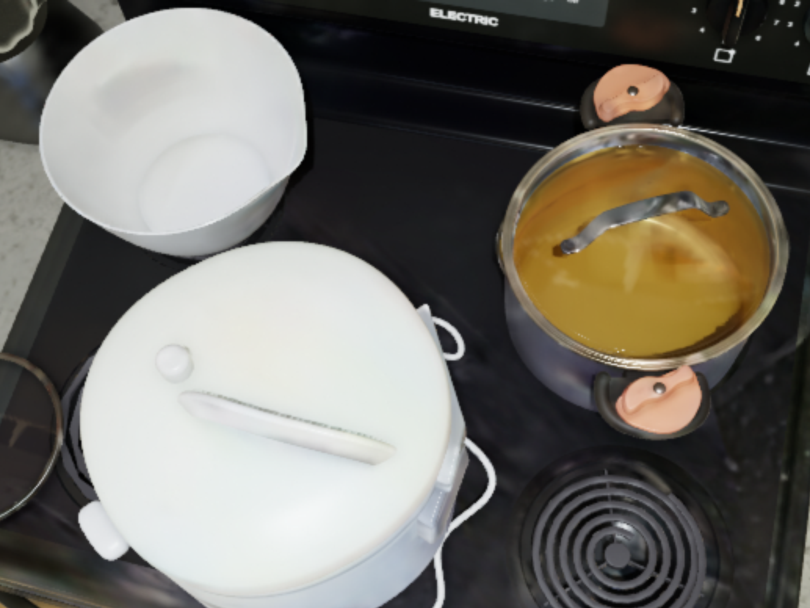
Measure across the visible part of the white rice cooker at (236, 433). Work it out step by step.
Physical span ≈ 27.1 cm
Endpoints: (79, 431), (464, 437)
Apparent span = √((464 - 79)² + (437 - 431)²) = 385 px
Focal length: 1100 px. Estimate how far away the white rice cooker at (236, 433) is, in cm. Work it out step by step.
Distance from the camera = focal length × physical span / apparent span = 1100 × 27.1 / 385 = 77.4 cm
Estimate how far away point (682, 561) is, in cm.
92.2
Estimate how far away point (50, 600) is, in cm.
103.6
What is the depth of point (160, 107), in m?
1.132
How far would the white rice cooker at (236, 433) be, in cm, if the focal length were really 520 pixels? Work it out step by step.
Distance from the camera = focal length × physical span / apparent span = 520 × 27.1 / 385 = 36.6 cm
